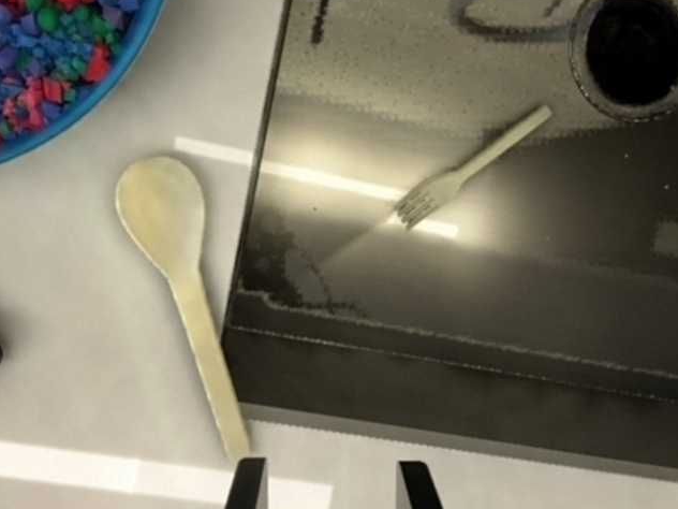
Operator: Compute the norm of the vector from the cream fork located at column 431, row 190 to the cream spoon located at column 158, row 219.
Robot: about 9.7 inches
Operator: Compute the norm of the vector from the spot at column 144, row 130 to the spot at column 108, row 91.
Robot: about 2.6 inches
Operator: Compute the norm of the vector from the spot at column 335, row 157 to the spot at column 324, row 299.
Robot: about 4.3 inches
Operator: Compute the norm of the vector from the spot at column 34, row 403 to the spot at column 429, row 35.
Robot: about 14.0 inches
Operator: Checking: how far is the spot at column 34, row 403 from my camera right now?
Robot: about 9.5 inches
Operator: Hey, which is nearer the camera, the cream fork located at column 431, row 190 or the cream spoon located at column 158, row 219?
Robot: the cream spoon
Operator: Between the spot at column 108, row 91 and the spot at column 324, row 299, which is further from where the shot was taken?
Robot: the spot at column 324, row 299
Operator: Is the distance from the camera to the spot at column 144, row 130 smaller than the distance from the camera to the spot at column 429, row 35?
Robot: yes
